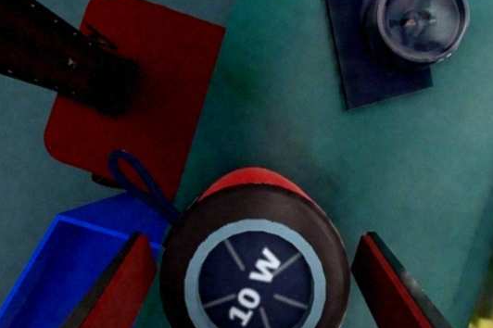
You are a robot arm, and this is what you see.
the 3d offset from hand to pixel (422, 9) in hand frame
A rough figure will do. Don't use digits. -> Thirteen centimetres right; eleven centimetres up; twelve centimetres forward.
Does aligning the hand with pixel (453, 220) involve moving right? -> Yep.
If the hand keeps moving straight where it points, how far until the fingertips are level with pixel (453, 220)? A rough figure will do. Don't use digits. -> Six centimetres.
